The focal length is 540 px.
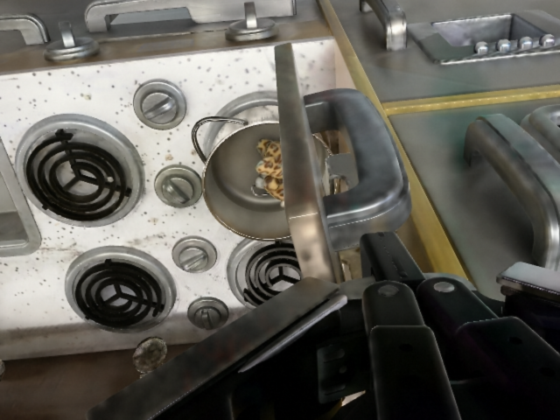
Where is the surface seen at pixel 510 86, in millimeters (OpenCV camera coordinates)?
(166, -89, 390)

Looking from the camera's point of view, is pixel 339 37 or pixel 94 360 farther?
pixel 94 360

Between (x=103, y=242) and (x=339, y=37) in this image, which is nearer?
(x=339, y=37)

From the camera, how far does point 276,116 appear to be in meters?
0.494

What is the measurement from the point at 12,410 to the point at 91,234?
0.806 feet

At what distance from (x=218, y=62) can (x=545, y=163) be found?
1.205 feet

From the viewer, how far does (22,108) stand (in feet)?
1.794

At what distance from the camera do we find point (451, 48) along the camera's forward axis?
0.465 m

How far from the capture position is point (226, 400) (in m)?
0.092

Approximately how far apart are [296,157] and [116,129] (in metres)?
0.439

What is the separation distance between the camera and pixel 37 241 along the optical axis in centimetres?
63.2

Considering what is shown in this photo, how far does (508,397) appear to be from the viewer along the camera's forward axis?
3.46 inches

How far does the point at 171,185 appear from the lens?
1.902ft

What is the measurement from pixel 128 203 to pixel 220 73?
178mm

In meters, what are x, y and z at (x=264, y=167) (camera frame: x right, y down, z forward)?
(-0.014, -0.040, 0.513)

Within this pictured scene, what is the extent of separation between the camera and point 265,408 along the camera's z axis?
4.14 inches

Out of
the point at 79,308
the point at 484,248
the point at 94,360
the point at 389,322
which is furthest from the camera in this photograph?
the point at 94,360
